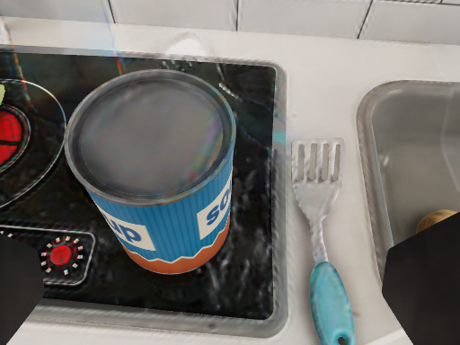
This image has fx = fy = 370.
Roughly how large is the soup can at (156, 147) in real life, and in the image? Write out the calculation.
True span ~ 9.6 cm
Endpoints: (111, 79), (222, 245)
Span in the image = sqrt((222 - 111)**2 + (245 - 79)**2) = 200 px
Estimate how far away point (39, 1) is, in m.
0.292
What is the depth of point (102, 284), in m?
0.190
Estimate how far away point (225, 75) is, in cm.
27.1
